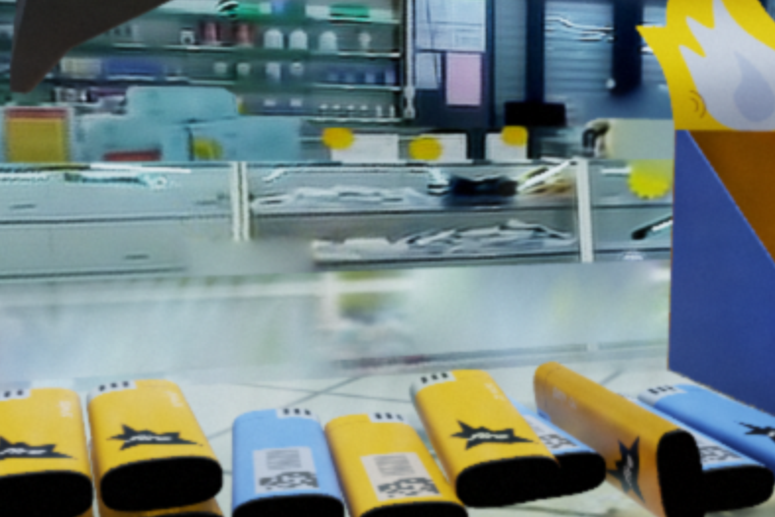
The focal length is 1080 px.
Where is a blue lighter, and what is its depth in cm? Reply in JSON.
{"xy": [305, 502], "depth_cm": 23.9}
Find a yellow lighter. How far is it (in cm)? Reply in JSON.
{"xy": [654, 443], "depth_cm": 24.7}
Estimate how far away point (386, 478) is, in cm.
25.2
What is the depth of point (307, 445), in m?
0.278
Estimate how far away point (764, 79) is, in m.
0.422
